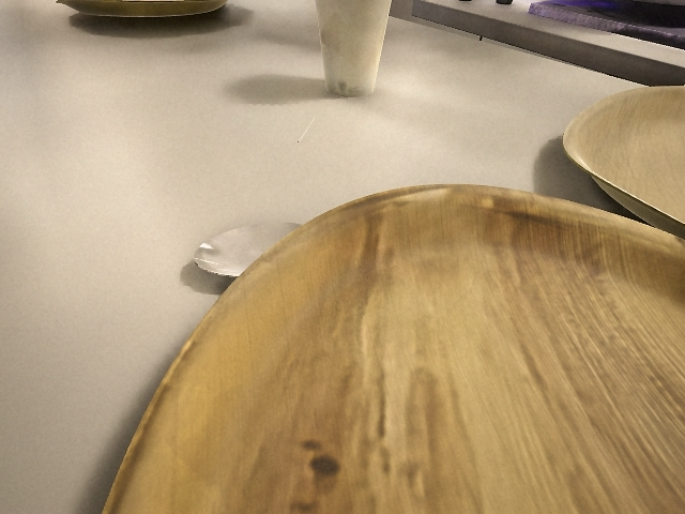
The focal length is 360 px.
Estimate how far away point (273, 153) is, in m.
0.26
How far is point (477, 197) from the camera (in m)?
0.17
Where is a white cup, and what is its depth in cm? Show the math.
Location: (346, 75)
Opposite edges: (321, 48), (382, 48)
Size in the image = 382 - 321 = 61 px
Real size ≈ 5.4 cm
Distance = focal length * real size / size in the image = 360 * 5.4 / 61 = 31.9 cm
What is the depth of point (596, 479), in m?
0.11
